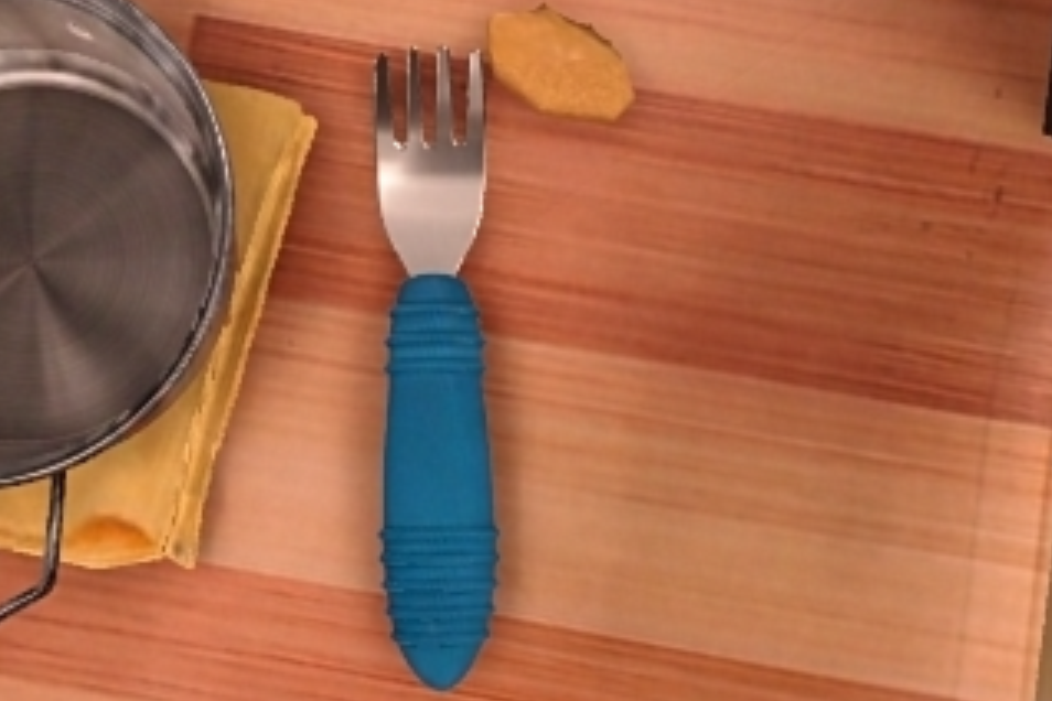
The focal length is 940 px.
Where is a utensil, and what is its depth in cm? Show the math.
Position in the image: (421, 457)
Endpoints: (434, 96), (439, 690)
Size in pixels = sqrt((439 - 434)^2 + (690 - 96)^2) = 594 px
True size ≈ 12.8 cm
Depth = focal length * true size / size in pixels = 940 * 12.8 / 594 = 20.3 cm
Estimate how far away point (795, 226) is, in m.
0.21
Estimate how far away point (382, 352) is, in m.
0.20
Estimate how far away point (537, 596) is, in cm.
20.0
